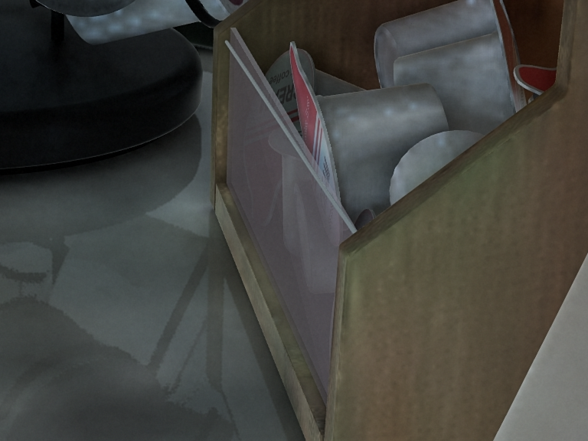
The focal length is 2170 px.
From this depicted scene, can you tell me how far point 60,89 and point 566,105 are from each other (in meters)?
0.23

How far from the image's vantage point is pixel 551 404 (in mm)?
210

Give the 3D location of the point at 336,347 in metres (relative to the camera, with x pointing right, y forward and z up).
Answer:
(0.008, 0.407, -0.024)

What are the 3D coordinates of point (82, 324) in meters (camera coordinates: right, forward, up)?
(-0.048, 0.492, -0.024)

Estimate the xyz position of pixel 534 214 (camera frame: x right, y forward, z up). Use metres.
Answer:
(0.044, 0.402, 0.001)

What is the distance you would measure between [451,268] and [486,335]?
1.6 cm

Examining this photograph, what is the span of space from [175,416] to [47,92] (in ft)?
0.57

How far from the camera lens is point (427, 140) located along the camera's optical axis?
1.409ft

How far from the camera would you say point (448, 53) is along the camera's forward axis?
0.49m

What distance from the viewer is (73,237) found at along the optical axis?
0.55 metres

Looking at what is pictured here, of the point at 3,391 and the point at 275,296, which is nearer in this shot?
the point at 3,391

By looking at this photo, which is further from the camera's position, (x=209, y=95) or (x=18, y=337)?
(x=209, y=95)

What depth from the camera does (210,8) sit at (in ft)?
1.98

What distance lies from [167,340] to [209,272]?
0.04 m

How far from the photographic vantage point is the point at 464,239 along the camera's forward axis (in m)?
0.40

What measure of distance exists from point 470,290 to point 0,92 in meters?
0.23

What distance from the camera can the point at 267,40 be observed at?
0.55 m

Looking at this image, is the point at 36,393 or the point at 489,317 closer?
the point at 489,317

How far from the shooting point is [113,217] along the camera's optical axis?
0.56 m

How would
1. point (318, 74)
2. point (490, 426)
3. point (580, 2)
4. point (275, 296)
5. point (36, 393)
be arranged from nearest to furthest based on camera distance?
point (580, 2) < point (490, 426) < point (36, 393) < point (275, 296) < point (318, 74)

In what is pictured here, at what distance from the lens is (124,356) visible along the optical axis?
47.6cm

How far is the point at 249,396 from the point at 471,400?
0.207ft

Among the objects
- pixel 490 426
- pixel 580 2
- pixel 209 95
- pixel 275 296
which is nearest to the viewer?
pixel 580 2
